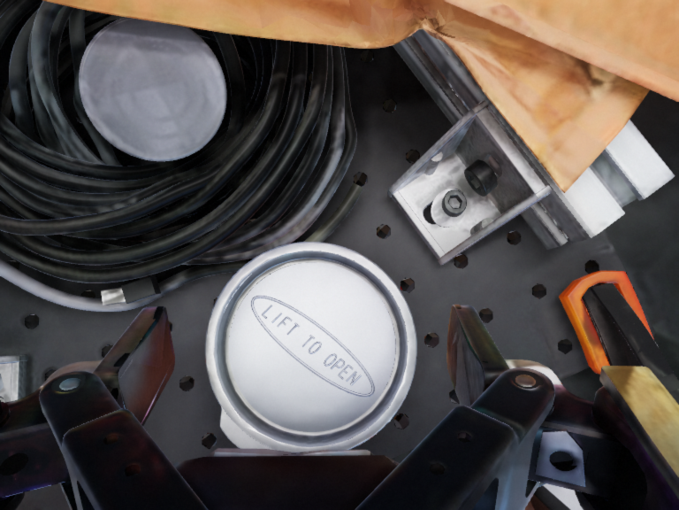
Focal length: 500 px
Please tell me whether the point at (115, 393) or the grey cylinder at (164, 79) is farther from the camera. Use a full sentence.
Answer: Of the point at (115, 393) and the grey cylinder at (164, 79), the more remote from the camera is the grey cylinder at (164, 79).
From the camera, how far is the point at (566, 424)? [cm] Use a full sentence.
Answer: Looking through the camera, the point at (566, 424) is about 10.4 centimeters away.
Need to know the nearer one: the point at (368, 389) or the point at (493, 437). Use a full sentence.
Answer: Between the point at (368, 389) and the point at (493, 437), the one more in the foreground is the point at (493, 437).
The point at (469, 488) and the point at (295, 166): which one is nearer to the camera? Use a full sentence.
Answer: Between the point at (469, 488) and the point at (295, 166), the one more in the foreground is the point at (469, 488).
If I'm looking through this camera, how far away is the point at (636, 455)? [cm] Use a full sentence.
Answer: The point at (636, 455) is at a depth of 9.2 centimeters.
Please determine how far apart the grey cylinder at (164, 79) and the point at (295, 166) are. [cm] Use a full sentence.
Answer: The 3D distance between the grey cylinder at (164, 79) and the point at (295, 166) comes to 7.6 centimeters.
How far are the point at (636, 455) and the point at (493, 437) from each other? [cm] Use a full sentence.
Answer: In the real scene, the point at (636, 455) and the point at (493, 437) are separated by 2.9 centimeters, point to point.
